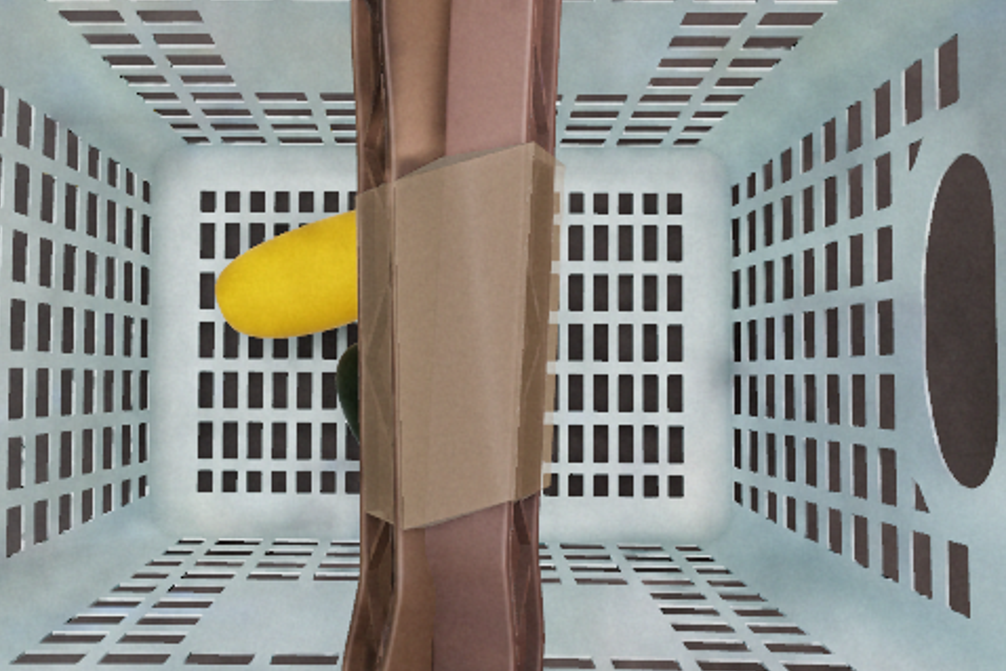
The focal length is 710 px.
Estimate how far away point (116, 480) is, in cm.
36.1
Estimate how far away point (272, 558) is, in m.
0.36
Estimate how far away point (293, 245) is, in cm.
35.6
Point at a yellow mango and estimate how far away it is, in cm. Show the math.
Location: (264, 301)
Edges: (279, 235), (308, 334)
Apparent size = √((308 − 279)² + (334 − 235)²) = 103 px
Physical size ≈ 5.2 cm
Distance = focal length × physical size ÷ apparent size = 710 × 5.2 ÷ 103 = 35.8 cm
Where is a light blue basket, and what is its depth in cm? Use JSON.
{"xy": [466, 224], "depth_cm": 9.1}
